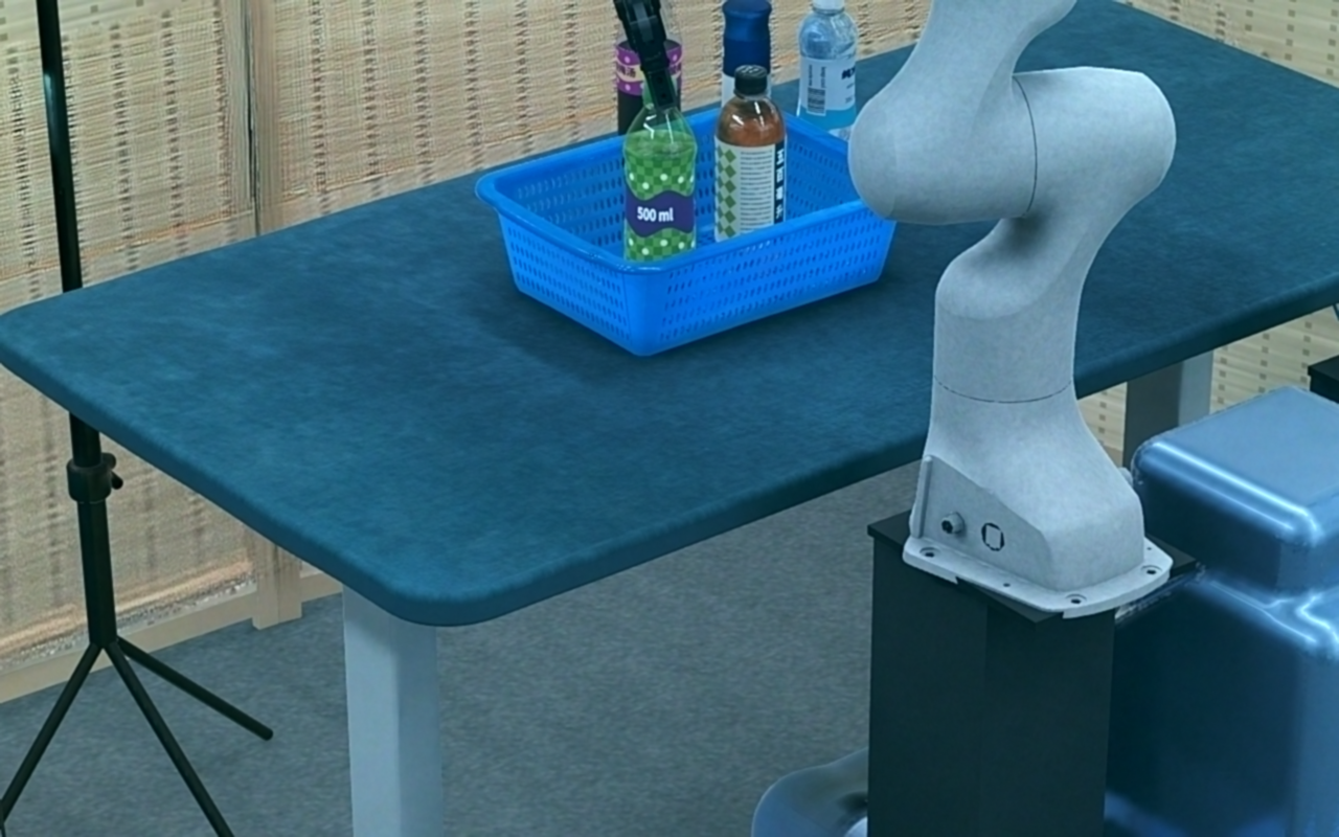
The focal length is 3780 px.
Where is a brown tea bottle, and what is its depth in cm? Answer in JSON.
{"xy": [743, 126], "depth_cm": 343.3}
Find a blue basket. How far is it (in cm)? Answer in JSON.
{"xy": [570, 269], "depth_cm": 338.1}
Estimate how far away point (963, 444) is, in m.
2.97
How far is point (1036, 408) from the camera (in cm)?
295.4
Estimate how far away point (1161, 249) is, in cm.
357.0
